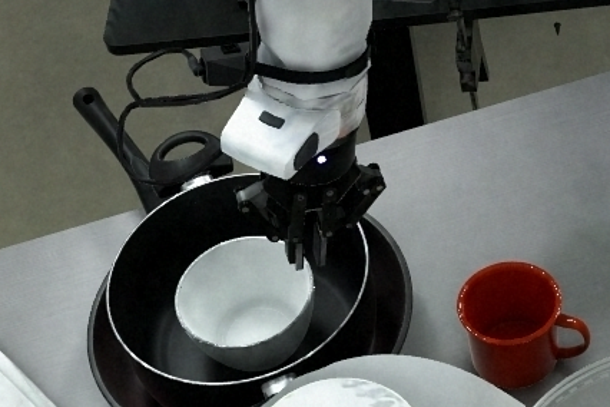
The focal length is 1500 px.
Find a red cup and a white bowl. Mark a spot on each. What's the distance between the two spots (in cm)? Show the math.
Red cup: at (501, 310), depth ~ 139.7 cm
White bowl: at (267, 308), depth ~ 146.1 cm
Difference in the image plane ~ 21.8 cm
Depth difference = 146.1 - 139.7 = 6.4 cm
Distance = sqrt(difference in the image plane**2 + depth difference**2) = sqrt(21.8**2 + 6.4**2) = 22.7 cm
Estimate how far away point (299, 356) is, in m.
1.429
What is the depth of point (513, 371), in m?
1.344
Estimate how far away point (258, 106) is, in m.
1.163
